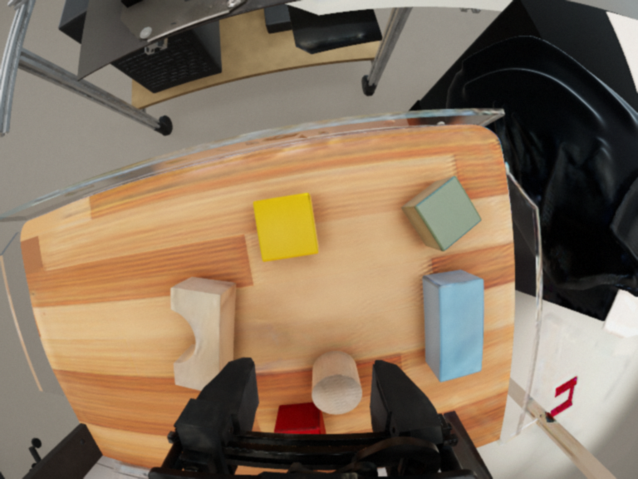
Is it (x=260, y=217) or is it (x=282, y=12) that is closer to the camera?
(x=260, y=217)

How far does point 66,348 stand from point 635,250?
0.536 metres

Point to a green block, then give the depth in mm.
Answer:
[450,213], 143 mm

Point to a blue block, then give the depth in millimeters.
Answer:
[458,310], 148 millimeters

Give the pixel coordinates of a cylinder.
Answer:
(330,380)

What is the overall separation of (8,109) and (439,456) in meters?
0.479

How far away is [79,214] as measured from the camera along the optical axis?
6.82 inches

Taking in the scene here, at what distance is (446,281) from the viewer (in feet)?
0.503

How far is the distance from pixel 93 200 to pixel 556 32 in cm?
46.9

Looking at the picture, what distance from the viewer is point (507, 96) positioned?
0.262 meters

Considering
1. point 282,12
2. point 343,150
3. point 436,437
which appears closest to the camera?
point 436,437

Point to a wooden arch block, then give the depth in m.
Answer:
[204, 302], 0.147 m

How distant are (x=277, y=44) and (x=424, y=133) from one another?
49.3 cm

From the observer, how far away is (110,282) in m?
0.177

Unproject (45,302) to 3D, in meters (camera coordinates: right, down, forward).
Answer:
(-0.238, 0.054, 0.180)

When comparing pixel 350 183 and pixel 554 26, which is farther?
pixel 554 26

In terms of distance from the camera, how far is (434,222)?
0.144m

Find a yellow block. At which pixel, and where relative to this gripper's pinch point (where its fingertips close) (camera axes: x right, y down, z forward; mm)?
(274,220), offset (-19, -74, 19)

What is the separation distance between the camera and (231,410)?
0.089m

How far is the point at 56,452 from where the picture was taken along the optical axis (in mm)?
140

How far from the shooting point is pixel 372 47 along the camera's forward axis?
0.509 meters

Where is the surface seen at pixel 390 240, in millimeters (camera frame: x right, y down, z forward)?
(42, 1, 174)
